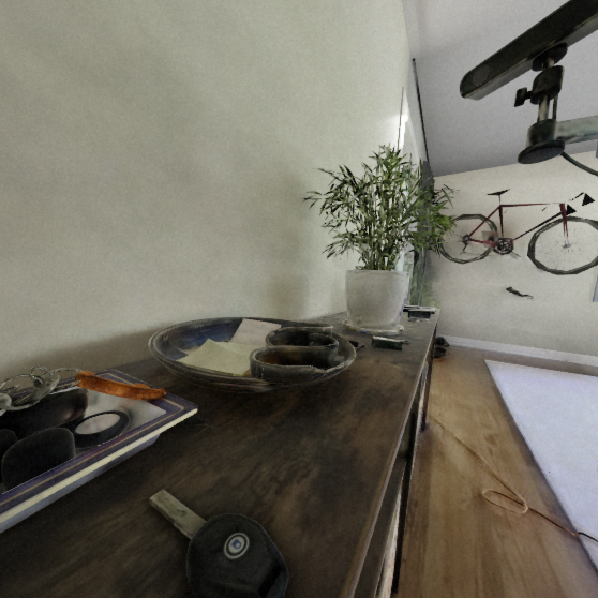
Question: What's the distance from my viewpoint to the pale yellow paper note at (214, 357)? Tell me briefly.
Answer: Somewhere near 314mm.

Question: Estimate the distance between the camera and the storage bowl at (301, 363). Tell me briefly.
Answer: Around 275mm.

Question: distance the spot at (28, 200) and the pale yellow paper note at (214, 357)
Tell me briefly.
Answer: It's about 262mm.

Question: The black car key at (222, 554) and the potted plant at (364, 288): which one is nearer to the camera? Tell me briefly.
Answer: The black car key is in front.

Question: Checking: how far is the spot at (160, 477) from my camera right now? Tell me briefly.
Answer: Close to 148mm.

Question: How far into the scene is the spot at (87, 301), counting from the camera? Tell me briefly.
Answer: Close to 306mm.

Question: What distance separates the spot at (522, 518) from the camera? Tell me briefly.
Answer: It's about 847mm away.

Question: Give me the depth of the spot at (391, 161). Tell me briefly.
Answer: Its depth is about 558mm.

